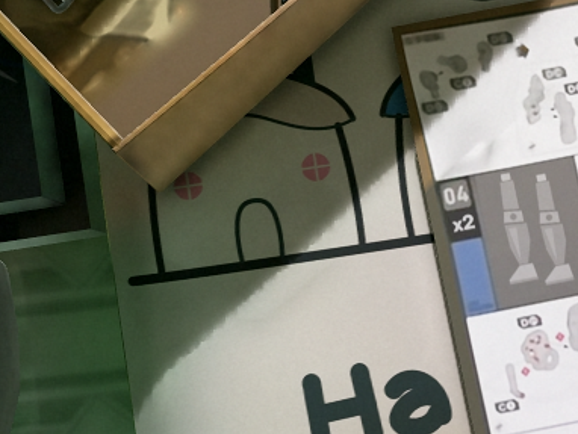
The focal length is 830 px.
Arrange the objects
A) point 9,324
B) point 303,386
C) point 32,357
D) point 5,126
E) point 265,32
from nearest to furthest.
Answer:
1. point 9,324
2. point 265,32
3. point 303,386
4. point 5,126
5. point 32,357

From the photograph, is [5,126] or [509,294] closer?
[509,294]

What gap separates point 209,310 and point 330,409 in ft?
0.233

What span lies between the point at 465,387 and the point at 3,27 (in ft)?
0.812

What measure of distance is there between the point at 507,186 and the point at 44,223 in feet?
0.902

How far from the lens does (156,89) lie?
1.247 ft

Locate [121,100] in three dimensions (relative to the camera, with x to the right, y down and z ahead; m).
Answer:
(-0.077, -0.053, 0.379)

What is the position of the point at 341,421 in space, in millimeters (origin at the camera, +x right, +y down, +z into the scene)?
(24, 93, 378)

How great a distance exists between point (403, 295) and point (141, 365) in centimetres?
12.5

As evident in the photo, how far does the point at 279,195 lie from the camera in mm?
383

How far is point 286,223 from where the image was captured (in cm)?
38.3

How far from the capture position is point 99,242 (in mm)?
659

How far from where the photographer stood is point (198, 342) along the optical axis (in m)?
0.377

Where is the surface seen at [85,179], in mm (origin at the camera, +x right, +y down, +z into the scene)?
(-126, -23, 510)

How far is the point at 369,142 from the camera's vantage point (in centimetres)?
38.7

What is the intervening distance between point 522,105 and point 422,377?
0.437ft

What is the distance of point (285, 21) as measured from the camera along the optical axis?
28.2cm

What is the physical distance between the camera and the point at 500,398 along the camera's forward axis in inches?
14.89

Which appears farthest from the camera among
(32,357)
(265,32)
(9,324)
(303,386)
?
(32,357)

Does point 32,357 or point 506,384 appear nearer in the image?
point 506,384

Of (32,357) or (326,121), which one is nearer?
(326,121)

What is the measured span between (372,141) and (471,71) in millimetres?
55

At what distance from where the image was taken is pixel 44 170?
0.459m
